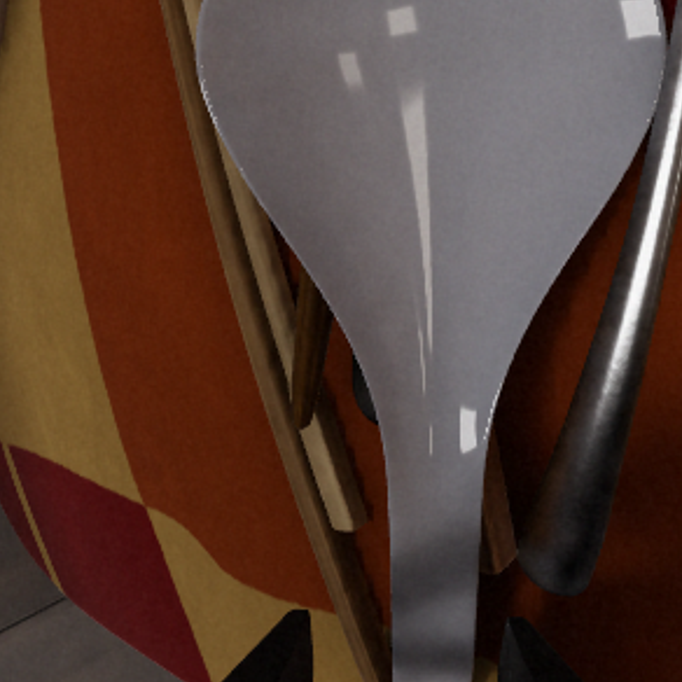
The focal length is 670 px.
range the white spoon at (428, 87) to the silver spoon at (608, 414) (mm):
51
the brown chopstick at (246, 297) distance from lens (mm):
128
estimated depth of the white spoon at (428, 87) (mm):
84
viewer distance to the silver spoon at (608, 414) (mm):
87
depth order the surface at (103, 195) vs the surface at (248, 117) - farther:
surface at (103, 195)
